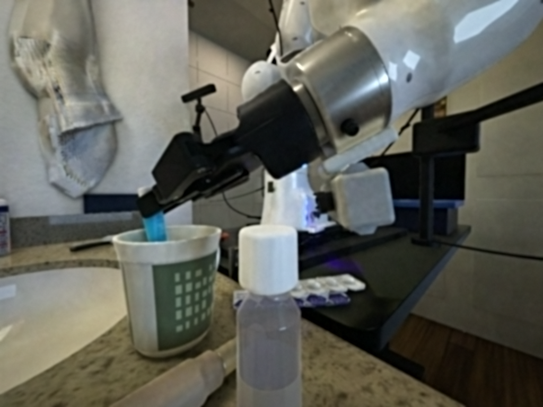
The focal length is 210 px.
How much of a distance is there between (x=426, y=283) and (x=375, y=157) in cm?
84.9

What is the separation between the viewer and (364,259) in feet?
1.472

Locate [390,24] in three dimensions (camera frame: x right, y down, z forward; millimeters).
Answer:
(79, -120, 140)

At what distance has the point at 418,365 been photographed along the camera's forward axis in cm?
84.3

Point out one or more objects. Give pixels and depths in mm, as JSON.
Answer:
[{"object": "hanging towel", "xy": [55, 46], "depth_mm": 559}, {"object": "mug", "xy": [157, 316], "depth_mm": 169}, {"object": "dark blue slab", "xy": [102, 201], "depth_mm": 688}]

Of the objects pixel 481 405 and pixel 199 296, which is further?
pixel 481 405

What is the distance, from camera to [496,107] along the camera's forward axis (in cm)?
39.0

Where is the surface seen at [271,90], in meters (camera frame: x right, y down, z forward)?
(0.000, -0.087, 0.162)

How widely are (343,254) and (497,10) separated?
1.336 ft

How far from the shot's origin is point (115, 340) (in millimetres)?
200

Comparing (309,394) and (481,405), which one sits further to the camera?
(481,405)

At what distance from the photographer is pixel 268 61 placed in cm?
82.4

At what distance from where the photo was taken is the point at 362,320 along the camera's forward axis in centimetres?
23.0

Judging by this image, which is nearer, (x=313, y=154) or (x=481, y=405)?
(x=313, y=154)

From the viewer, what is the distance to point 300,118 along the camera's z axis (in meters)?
0.153

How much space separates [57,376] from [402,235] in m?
0.775

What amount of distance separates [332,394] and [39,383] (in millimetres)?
213

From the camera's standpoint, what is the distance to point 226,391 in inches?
5.81
